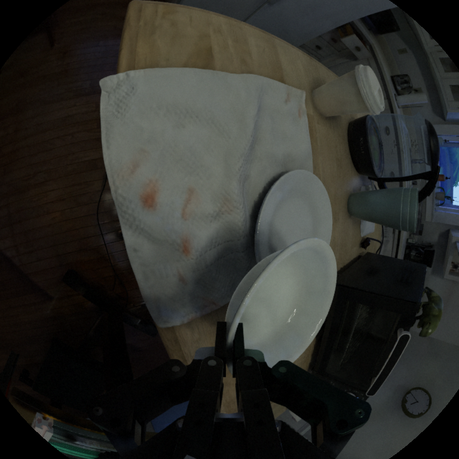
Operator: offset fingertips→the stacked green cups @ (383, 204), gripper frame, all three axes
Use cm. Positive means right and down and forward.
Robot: [+29.7, -9.7, +17.3]
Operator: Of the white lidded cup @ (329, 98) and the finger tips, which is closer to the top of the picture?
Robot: the white lidded cup @ (329, 98)
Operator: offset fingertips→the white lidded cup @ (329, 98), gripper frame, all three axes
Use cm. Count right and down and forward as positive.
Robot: [+16.8, -27.4, +15.7]
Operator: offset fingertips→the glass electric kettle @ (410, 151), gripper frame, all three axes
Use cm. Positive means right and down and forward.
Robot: [+35.7, -20.9, +14.4]
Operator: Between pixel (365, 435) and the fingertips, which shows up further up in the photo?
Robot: the fingertips
